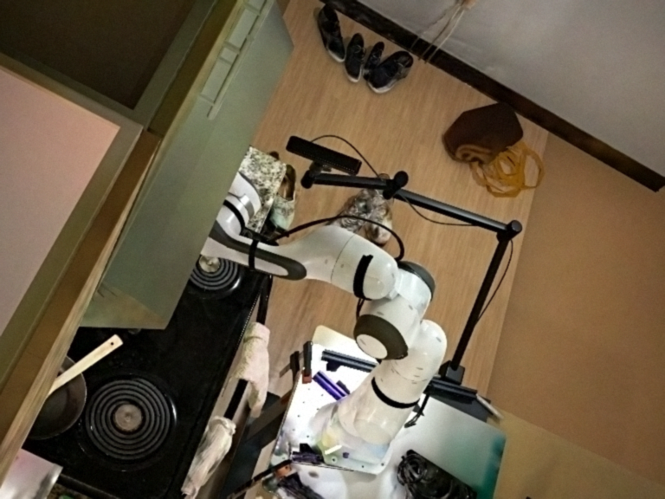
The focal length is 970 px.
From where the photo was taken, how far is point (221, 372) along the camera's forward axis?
231.5cm

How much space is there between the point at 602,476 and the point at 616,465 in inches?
2.58

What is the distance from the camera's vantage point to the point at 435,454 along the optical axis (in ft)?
8.474

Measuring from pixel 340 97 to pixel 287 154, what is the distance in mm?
400

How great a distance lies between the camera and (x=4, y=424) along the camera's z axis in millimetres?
783

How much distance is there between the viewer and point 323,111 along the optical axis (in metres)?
3.943

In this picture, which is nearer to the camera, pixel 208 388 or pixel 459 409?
pixel 208 388

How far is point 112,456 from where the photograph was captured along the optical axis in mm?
2131

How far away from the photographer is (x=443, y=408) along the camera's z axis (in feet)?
8.697

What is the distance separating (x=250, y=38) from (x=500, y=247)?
1.319 meters

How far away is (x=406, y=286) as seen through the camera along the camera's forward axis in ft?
6.276

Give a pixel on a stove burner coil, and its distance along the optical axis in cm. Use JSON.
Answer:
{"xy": [126, 417], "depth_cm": 217.9}

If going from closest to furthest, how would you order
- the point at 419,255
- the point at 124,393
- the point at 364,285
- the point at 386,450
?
1. the point at 364,285
2. the point at 124,393
3. the point at 386,450
4. the point at 419,255

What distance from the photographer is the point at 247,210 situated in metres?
1.936

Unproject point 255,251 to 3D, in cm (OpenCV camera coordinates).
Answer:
(-14.8, 0.4, 186.6)

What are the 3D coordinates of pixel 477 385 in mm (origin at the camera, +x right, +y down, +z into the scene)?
(551, 515, 3669)

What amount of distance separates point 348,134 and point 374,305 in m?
2.123

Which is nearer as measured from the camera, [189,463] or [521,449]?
[189,463]
